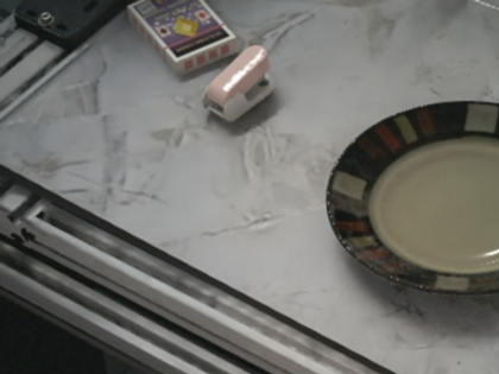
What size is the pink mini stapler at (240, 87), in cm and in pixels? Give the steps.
Real size ≈ 6.5 cm
Edges: (215, 113), (269, 60)
Size in the image = √((269 - 215)² + (113 - 60)²) = 76 px
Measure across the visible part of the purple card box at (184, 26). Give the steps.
Real size ≈ 6.4 cm
Edges: (155, 51), (208, 6)
Size in the image = √((208 - 155)² + (51 - 6)²) = 70 px
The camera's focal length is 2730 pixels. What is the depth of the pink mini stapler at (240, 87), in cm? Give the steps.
Depth = focal length × real size / size in the image = 2730 × 6.5 / 76 = 233.5 cm
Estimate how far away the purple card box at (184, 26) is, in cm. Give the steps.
Depth = focal length × real size / size in the image = 2730 × 6.4 / 70 = 249.6 cm
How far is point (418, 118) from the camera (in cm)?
227.5
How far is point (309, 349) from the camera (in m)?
2.160
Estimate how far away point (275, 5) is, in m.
2.422
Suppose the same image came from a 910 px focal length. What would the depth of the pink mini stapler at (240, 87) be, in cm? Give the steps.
Depth = focal length × real size / size in the image = 910 × 6.5 / 76 = 77.8 cm
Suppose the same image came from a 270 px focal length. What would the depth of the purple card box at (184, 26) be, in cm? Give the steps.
Depth = focal length × real size / size in the image = 270 × 6.4 / 70 = 24.7 cm
